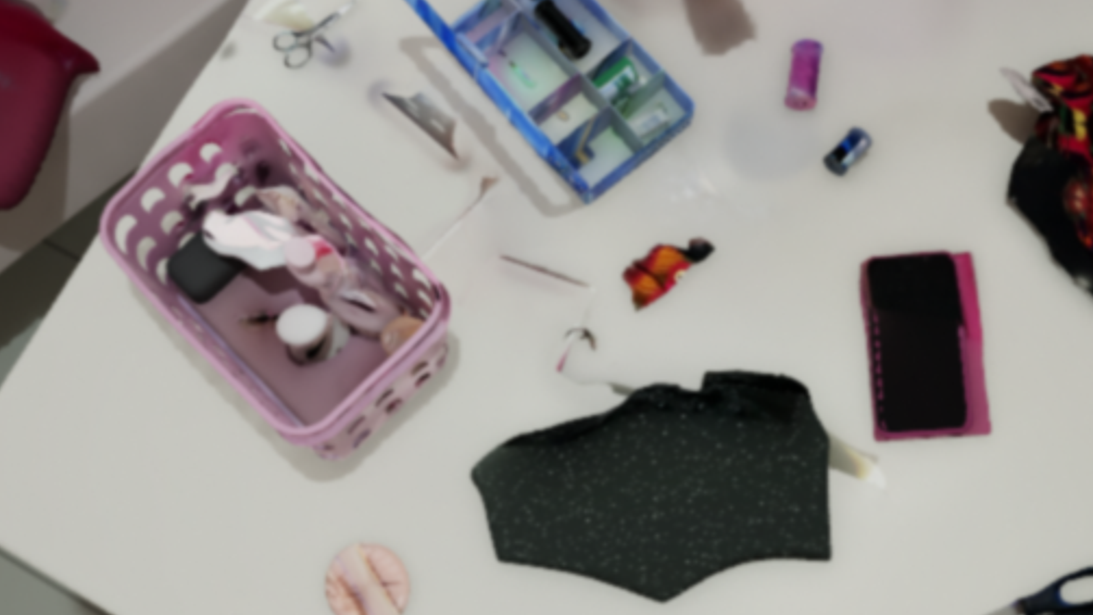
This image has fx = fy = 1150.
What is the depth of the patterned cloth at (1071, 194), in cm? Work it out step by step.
True span ≈ 18.2 cm
Edges: (1071, 59), (1071, 275)
Span in the image = 275 - 59 = 216 px
Depth = focal length × true span / span in the image = 1150 × 18.2 / 216 = 96.9 cm
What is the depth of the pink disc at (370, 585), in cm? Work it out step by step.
True span ≈ 6.8 cm
Edges: (325, 585), (410, 585)
Span in the image = 410 - 325 = 85 px
Depth = focal length × true span / span in the image = 1150 × 6.8 / 85 = 92.0 cm
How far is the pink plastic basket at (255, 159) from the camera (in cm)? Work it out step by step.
True span ≈ 27.0 cm
Edges: (157, 154), (406, 403)
Span in the image = √((406 - 157)² + (403 - 154)²) = 352 px
Depth = focal length × true span / span in the image = 1150 × 27.0 / 352 = 88.2 cm
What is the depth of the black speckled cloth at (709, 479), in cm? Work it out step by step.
True span ≈ 26.7 cm
Edges: (491, 537), (829, 448)
Span in the image = √((829 - 491)² + (537 - 448)²) = 350 px
Depth = focal length × true span / span in the image = 1150 × 26.7 / 350 = 87.7 cm
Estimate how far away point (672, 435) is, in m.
0.869
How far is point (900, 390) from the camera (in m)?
0.897
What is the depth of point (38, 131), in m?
1.258
